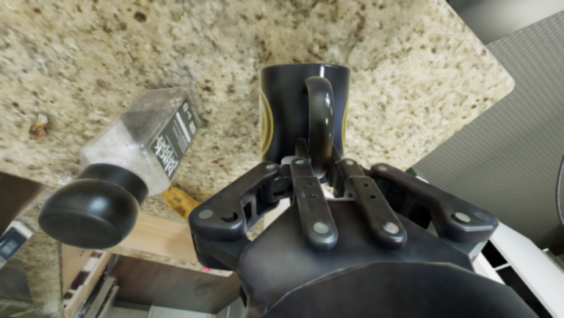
Operator: Tell me whether the jaws would still fall short of the black pepper container @ (153, 140) once pushed 22 millimetres along their axis.
Robot: No
Operator: How do I reposition the tool tip sideways and up or down so it's aimed at the black pepper container @ (153, 140) in mm?
Robot: Left 132 millimetres and up 4 millimetres
